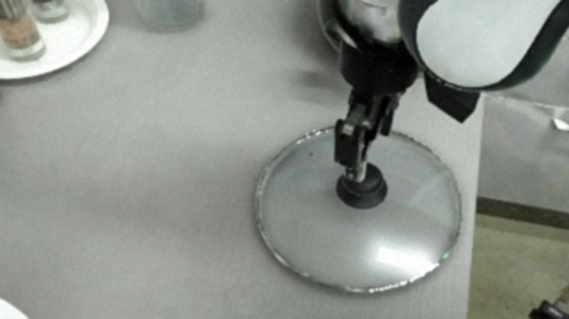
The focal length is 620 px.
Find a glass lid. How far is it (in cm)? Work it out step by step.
Location: (382, 221)
Endpoints: (255, 205), (462, 215)
Size in the image = sqrt((462 - 255)^2 + (215 - 205)^2) = 207 px
Real size ≈ 24.3 cm
Depth = focal length * real size / size in the image = 620 * 24.3 / 207 = 72.8 cm
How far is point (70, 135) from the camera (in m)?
0.794
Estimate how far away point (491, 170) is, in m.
1.695
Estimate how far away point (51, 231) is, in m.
0.707
